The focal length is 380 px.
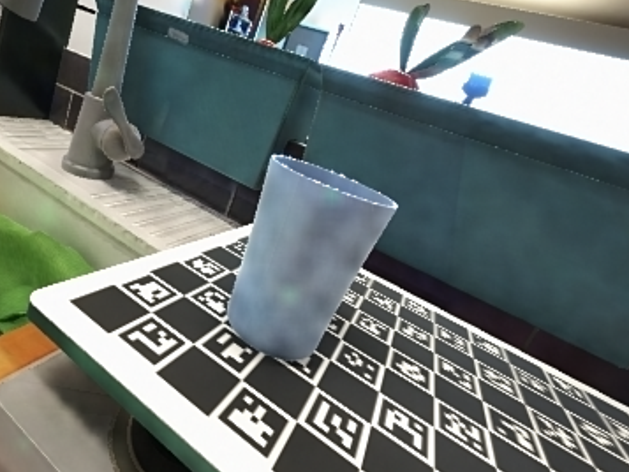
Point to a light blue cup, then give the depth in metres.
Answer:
[314,252], 0.127 metres

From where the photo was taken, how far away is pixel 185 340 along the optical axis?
0.13 meters

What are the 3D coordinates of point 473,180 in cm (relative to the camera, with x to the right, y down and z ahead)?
(10.0, -4.1, 26.8)

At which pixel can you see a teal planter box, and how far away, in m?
[606,258], 0.261 m

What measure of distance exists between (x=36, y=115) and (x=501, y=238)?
0.51m

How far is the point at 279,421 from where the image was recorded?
4.71 inches

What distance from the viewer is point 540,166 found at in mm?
254

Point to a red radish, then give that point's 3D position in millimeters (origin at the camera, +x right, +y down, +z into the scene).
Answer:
[434,64], at (85, -130, 280)

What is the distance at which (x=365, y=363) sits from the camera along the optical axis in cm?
17.1

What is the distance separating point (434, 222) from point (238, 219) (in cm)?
18.0

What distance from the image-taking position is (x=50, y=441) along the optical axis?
0.11 metres

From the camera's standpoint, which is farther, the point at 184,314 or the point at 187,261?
the point at 187,261

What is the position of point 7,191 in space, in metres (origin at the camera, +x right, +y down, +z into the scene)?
(-0.294, -0.043, 0.308)

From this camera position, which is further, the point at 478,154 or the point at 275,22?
the point at 275,22

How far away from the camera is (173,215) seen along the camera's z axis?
32.8 cm

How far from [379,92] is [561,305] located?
0.18 metres

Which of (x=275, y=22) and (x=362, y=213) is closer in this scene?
(x=362, y=213)

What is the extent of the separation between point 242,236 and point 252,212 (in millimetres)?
128

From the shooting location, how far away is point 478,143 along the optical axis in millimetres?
259

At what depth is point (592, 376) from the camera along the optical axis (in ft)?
1.04
